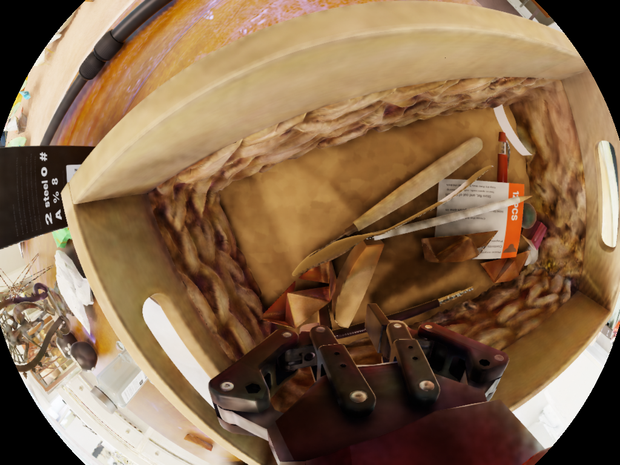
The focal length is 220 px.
The range from the camera to the spoon at pixel 335,247 is 5.3 inches.
Between the spoon at pixel 335,247 and the elongated orange-tan block at pixel 360,260, the distance is 0.8 inches.
Measured in 3D, the distance from the grey-green stone at pixel 530,216 to the spot at 482,298 is 3.4 inches.
Relative to the camera, the elongated orange-tan block at pixel 360,260 sits at a depth of 5.5 inches.
The camera is separated from the grey-green stone at pixel 530,216 by 4.8 inches.
The camera is separated from the spot at 329,252 by 5.2 inches.
Of the spot at 467,113 and the spot at 482,298, the camera is farther from the spot at 482,298.
